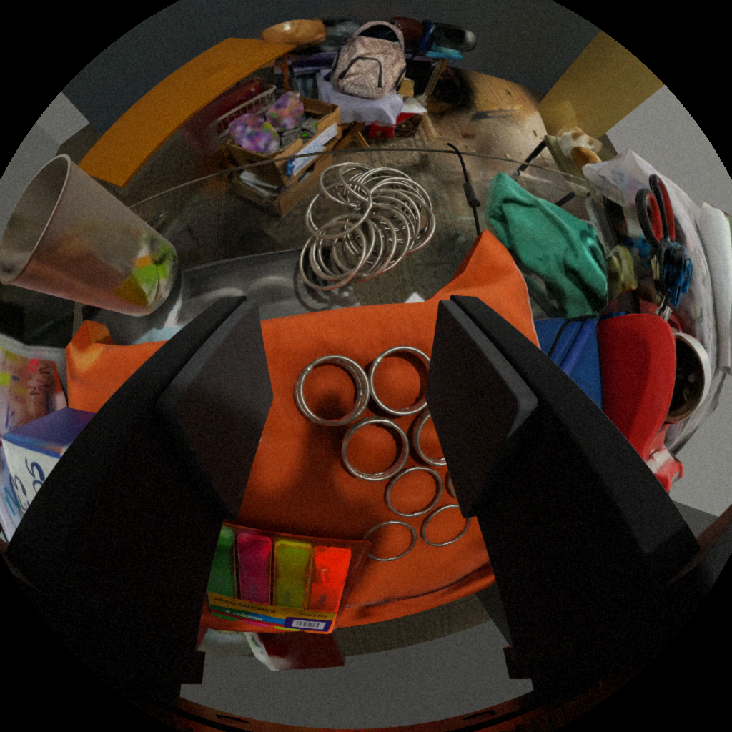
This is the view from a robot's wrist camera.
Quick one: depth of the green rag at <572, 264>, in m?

Approximately 0.189 m.

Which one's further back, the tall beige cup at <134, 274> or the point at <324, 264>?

I'd go with the point at <324, 264>.

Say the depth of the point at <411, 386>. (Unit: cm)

It's 15.3 cm away.

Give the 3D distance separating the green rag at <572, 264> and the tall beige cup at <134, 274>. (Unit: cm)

~33.6 cm

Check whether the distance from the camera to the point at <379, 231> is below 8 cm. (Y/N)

N

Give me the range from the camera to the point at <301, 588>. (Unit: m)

It's 0.142 m away.

